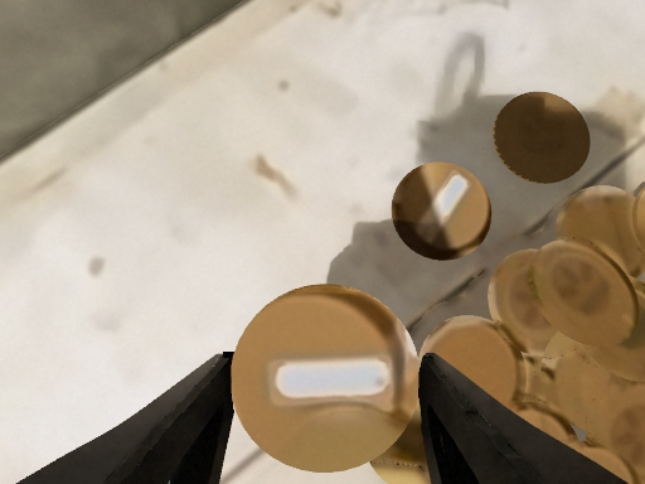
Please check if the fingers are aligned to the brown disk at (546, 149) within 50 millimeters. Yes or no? no
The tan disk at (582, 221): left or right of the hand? Right, I think.
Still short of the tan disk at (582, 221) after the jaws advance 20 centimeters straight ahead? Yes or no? no
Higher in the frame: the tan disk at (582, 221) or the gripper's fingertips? In the frame, the tan disk at (582, 221) appears higher than the gripper's fingertips.
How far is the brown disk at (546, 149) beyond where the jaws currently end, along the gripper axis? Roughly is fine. Around 12 centimeters forward.
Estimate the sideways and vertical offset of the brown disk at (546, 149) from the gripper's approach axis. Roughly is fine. You'd move 12 centimeters right and 5 centimeters up.
